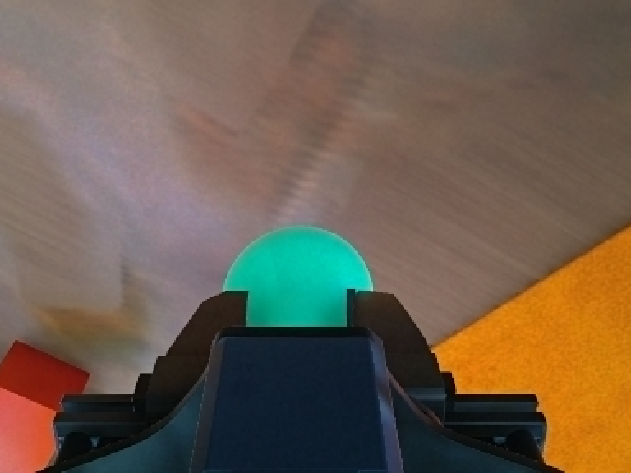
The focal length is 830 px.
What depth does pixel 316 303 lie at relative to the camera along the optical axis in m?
0.20

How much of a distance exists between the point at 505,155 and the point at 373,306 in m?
0.10

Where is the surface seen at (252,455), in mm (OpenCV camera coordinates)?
(-8, 29, 109)

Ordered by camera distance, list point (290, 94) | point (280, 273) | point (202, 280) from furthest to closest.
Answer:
point (202, 280) → point (290, 94) → point (280, 273)

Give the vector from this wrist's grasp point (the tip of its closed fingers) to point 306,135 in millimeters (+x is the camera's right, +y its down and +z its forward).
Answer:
(1, -54, 58)

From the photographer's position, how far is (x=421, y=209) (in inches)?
10.97

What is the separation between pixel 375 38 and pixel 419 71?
0.02 metres

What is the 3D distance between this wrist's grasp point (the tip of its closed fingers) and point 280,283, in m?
0.01

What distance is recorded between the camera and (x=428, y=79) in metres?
0.26

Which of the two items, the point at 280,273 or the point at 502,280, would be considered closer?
the point at 280,273

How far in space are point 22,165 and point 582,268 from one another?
19.1 cm

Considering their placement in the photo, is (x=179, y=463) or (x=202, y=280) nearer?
(x=179, y=463)

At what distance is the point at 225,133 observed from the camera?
0.27 m

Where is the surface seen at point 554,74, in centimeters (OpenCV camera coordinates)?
(7.5, -5.1, 26.2)

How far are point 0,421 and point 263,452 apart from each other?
193 millimetres

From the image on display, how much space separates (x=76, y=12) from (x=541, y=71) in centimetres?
14.5

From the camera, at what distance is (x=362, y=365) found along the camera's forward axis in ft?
0.42

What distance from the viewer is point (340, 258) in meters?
0.21

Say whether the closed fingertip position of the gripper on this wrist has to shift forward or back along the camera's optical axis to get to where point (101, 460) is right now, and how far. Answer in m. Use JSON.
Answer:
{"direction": "back", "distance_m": 0.064}

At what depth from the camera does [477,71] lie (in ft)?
0.86

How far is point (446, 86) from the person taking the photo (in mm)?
263

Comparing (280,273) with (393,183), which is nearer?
(280,273)

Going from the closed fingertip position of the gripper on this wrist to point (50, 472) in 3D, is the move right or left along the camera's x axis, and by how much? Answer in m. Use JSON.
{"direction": "left", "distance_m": 0.043}

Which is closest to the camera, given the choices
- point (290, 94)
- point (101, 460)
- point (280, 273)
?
point (101, 460)

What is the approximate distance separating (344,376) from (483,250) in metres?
0.17

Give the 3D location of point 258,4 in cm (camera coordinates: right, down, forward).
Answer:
(-1.7, -7.1, 25.2)

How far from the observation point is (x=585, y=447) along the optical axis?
0.32 meters
